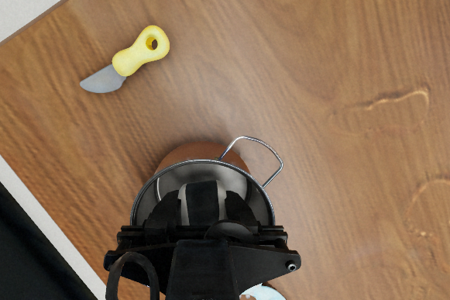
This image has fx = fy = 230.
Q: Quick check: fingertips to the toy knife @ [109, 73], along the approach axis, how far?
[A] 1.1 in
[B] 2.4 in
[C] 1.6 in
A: A
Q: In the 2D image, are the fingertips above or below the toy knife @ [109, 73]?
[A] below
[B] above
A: A
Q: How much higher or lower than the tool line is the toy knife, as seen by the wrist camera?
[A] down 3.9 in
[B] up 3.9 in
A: B
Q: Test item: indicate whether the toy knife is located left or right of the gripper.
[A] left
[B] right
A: A
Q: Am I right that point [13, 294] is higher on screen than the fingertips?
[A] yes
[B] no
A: B
